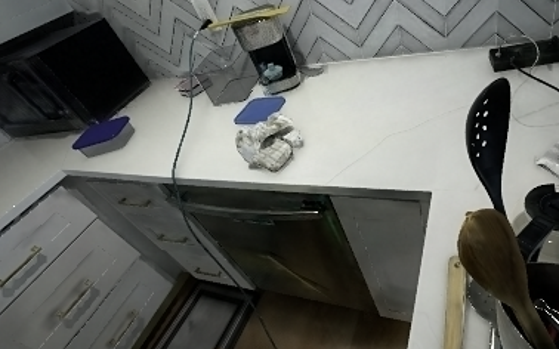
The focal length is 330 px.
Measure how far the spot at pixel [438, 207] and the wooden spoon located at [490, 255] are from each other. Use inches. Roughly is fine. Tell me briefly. roughly 15 in
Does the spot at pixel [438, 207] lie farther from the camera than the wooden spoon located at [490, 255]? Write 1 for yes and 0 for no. 1
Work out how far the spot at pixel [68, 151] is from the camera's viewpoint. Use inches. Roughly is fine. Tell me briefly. Close to 59 in.
